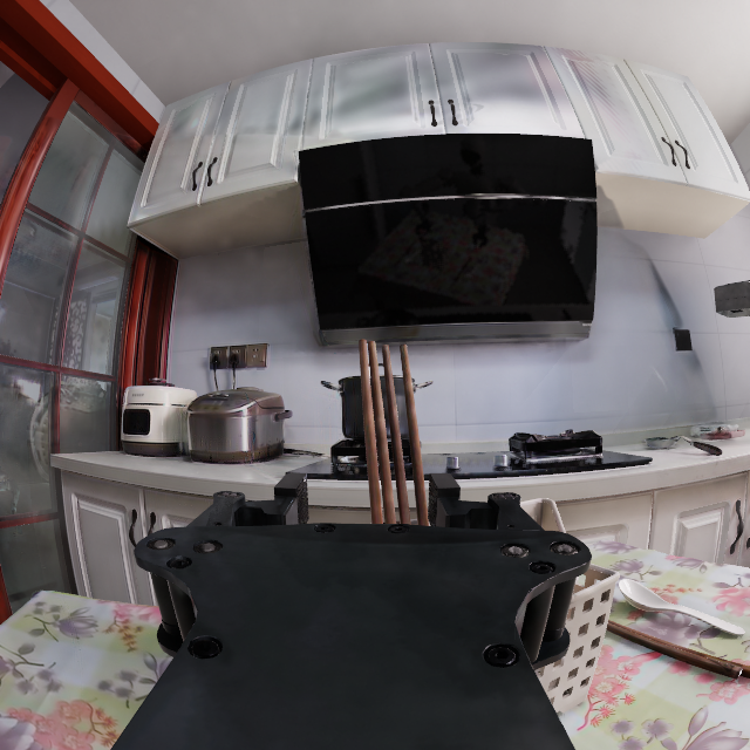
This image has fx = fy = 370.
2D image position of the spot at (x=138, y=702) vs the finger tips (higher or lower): Lower.
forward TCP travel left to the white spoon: 0.171 m.
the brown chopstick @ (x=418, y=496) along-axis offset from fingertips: 0.095 m.
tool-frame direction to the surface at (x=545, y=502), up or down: Down.
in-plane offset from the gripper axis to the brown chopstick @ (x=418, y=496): 0.030 m right, then 0.033 m down.
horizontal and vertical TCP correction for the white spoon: 0.288 m right, then 0.196 m down.
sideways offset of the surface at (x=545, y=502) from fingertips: 0.134 m right.
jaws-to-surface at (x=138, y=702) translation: 0.171 m left, then 0.197 m down, then 0.028 m forward.
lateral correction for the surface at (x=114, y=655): 0.227 m left.
